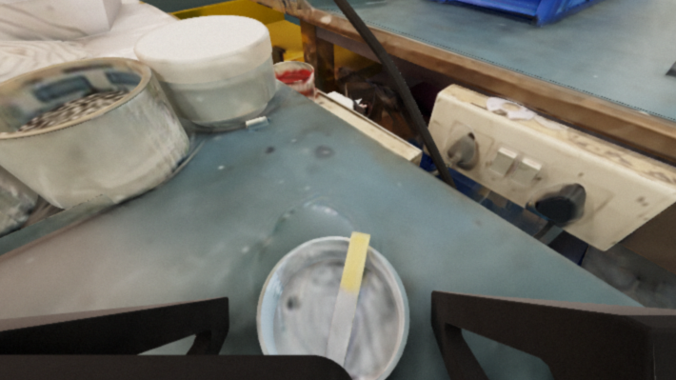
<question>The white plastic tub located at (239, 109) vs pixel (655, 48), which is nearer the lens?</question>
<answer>the white plastic tub located at (239, 109)</answer>
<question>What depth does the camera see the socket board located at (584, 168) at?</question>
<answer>9.3 inches</answer>
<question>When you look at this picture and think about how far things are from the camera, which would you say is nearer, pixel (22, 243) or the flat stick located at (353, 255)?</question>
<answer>the flat stick located at (353, 255)</answer>
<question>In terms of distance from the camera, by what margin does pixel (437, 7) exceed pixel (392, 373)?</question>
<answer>12.6 inches</answer>
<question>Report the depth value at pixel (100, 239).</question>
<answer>5.7 inches</answer>
